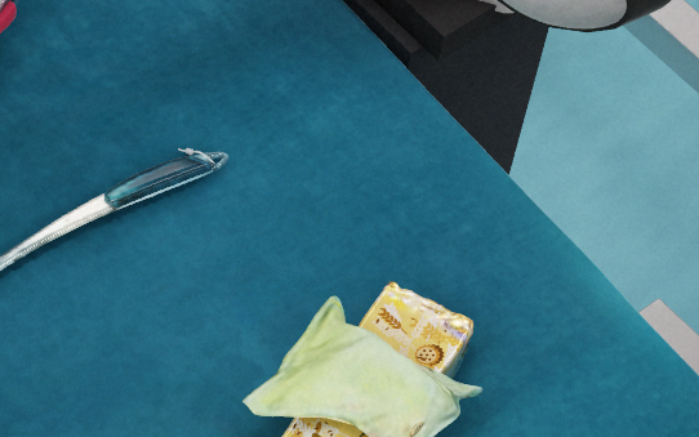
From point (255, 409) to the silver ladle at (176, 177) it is 0.7 ft.
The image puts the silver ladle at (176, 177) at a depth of 6.1 ft.
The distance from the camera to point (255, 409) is 5.6 ft.
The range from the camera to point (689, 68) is 9.1 ft.
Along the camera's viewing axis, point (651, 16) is 9.1 ft out.
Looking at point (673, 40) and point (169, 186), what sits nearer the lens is point (169, 186).
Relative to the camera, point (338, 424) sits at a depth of 5.7 ft.
